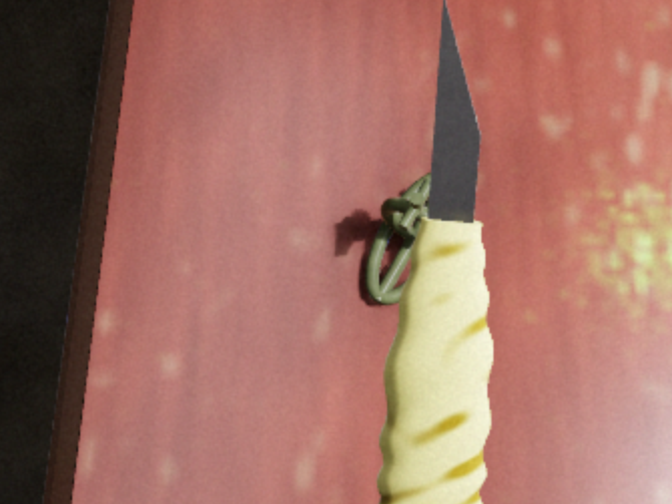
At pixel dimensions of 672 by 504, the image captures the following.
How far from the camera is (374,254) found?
206 millimetres

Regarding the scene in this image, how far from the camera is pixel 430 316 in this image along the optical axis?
0.10 m

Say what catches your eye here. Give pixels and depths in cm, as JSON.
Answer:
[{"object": "yellow handled knife", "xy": [440, 428], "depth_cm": 10.3}]

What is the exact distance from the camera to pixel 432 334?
101 millimetres

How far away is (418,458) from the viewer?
0.10 meters

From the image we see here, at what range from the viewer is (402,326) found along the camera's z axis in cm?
10.2

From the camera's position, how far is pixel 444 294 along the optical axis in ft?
0.33
